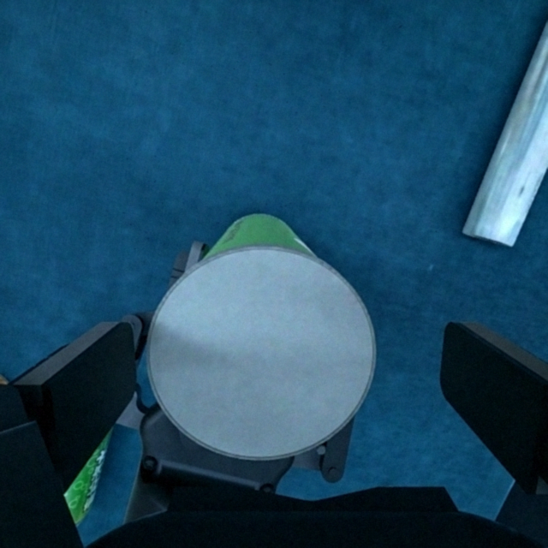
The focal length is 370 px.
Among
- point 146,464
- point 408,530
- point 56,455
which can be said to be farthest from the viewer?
point 146,464

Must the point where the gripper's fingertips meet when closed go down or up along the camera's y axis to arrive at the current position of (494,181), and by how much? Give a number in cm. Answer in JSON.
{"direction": "up", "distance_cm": 9.2}

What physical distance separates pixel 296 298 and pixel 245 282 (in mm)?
16

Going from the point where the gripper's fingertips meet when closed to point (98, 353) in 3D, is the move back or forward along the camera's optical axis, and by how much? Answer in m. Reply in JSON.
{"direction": "back", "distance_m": 0.027}

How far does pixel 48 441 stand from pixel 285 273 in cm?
6.7

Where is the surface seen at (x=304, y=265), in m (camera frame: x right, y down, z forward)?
(0.009, -0.002, 0.106)

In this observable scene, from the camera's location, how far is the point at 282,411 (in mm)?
116

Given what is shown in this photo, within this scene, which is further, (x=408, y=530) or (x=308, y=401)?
(x=308, y=401)

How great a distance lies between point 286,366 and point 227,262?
0.037m

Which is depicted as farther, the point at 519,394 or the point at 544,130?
the point at 544,130

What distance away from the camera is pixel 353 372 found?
11.4 cm

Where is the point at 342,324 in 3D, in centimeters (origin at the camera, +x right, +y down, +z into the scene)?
(2.1, 1.5, 11.1)

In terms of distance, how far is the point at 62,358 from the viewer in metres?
0.074

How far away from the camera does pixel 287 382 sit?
0.374 ft

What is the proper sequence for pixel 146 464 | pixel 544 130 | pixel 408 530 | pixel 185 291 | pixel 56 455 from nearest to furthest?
pixel 408 530, pixel 56 455, pixel 185 291, pixel 146 464, pixel 544 130

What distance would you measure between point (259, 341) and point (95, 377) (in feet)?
0.152

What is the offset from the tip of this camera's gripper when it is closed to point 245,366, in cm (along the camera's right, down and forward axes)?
(-1.3, 0.7, 0.4)

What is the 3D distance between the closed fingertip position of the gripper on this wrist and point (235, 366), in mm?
18

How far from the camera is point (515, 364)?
0.235 feet

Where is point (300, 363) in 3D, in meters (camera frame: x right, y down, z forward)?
(0.008, 0.027, 0.113)

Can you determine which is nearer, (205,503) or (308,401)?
(205,503)

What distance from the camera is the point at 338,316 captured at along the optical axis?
0.110 metres

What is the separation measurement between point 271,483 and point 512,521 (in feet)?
1.489

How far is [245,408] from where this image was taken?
0.378 feet

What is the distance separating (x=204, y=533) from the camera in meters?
0.035

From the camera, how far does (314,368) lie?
0.372 ft

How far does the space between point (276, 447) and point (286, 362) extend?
29mm
